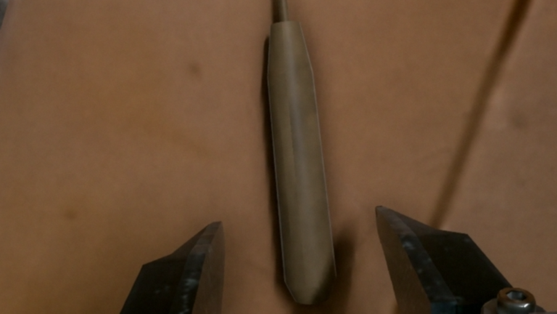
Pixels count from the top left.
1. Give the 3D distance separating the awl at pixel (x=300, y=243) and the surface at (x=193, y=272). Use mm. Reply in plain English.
As the crow flies, the awl at pixel (x=300, y=243) to the surface at (x=193, y=272) is 52 mm.
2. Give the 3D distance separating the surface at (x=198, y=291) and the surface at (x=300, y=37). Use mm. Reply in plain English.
As the crow flies, the surface at (x=198, y=291) to the surface at (x=300, y=37) is 82 mm.
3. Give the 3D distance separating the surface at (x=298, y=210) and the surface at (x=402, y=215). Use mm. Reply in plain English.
As the crow flies, the surface at (x=298, y=210) to the surface at (x=402, y=215) is 31 mm.
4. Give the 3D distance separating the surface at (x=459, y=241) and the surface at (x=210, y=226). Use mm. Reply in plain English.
As the crow flies, the surface at (x=459, y=241) to the surface at (x=210, y=226) is 63 mm.
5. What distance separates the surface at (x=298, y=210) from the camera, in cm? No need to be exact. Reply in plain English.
The surface at (x=298, y=210) is at a depth of 14 cm.
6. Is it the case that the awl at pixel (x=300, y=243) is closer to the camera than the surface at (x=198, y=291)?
no
